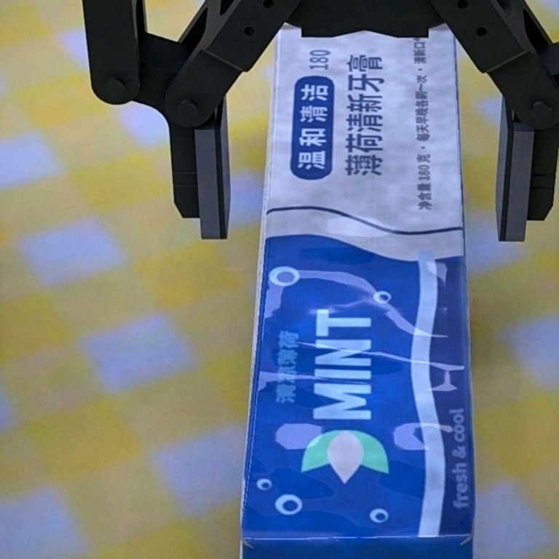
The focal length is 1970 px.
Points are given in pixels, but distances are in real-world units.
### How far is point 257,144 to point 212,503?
about 6.5 inches

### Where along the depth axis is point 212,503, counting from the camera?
about 20.6 inches

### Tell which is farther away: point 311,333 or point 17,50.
point 17,50

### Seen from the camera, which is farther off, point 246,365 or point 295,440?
point 246,365

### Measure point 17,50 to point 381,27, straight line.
about 9.9 inches

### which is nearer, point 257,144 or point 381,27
point 381,27

